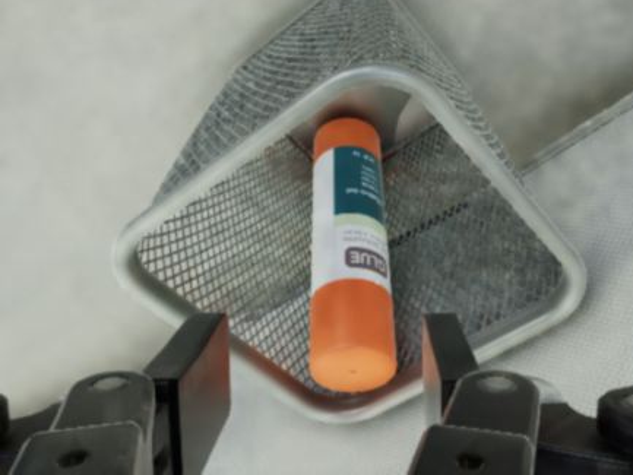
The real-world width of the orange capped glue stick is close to 2.5 centimeters.
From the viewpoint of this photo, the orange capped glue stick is 26.1 centimeters away.
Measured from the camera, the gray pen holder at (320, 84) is 15.2 centimeters away.
